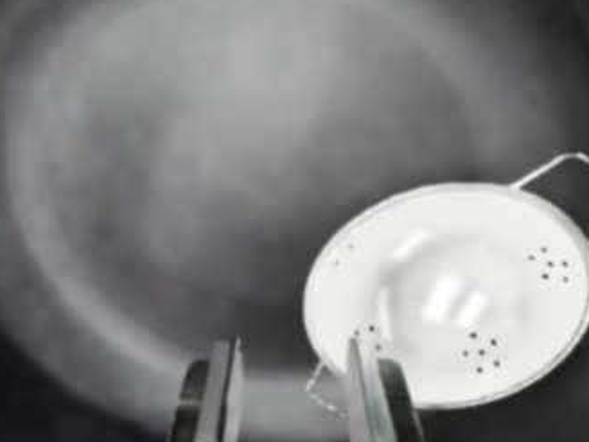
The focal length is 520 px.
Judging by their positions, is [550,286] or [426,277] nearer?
[550,286]

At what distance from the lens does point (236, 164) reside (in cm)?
19.6

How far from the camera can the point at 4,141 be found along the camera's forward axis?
18.8cm

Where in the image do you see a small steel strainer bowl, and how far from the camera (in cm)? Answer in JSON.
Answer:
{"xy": [431, 304], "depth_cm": 21.6}

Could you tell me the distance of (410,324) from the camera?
0.708 ft

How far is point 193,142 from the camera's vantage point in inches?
7.57

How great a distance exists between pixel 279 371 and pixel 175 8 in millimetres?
163

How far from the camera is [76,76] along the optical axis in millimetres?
180

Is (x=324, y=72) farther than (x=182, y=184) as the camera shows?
No

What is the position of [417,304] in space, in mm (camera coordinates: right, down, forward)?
(51, 35, 216)

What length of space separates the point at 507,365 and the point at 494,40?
12.0cm

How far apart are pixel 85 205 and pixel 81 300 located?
4.7 cm

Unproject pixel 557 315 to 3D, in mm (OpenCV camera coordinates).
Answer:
(95, 34, 187)

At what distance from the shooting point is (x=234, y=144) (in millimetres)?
193

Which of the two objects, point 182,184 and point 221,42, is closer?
point 221,42

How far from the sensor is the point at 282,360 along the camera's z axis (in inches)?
9.55

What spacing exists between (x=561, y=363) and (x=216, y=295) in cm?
13.9

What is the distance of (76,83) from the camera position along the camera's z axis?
0.182m
